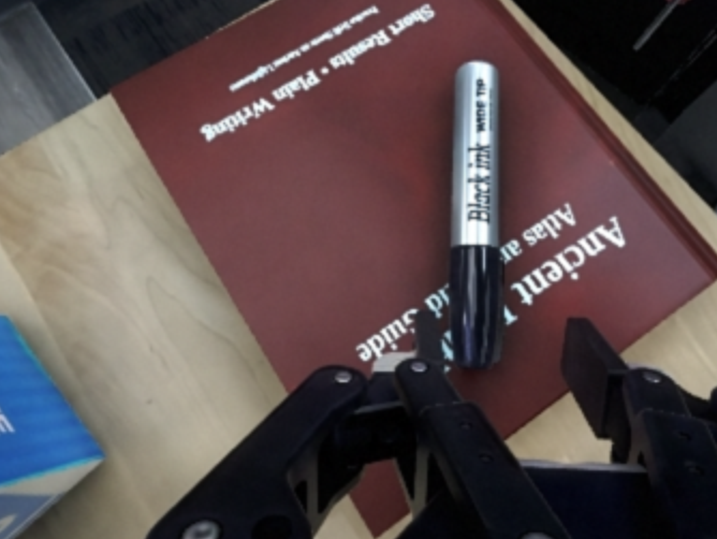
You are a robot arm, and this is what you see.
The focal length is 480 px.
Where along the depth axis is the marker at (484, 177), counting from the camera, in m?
0.203 metres
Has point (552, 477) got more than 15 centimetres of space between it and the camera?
nope
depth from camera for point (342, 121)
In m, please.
0.236 metres
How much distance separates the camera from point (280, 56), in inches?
9.7 inches
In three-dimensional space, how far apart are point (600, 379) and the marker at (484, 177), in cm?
10.2 centimetres
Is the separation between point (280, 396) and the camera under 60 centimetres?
yep
